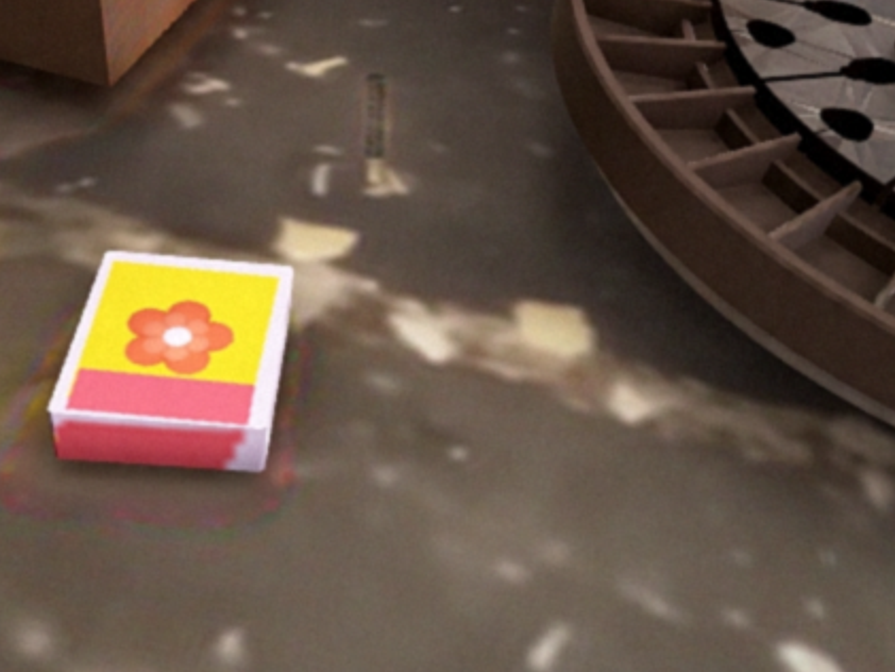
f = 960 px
What's the actual width across the yellow pink matchbox near 145,322, in millimetres? Number only.
Answer:
29
Estimate how far from the lens the yellow pink matchbox near 145,322 is. Answer in millimetres. Number only.
Answer:
139
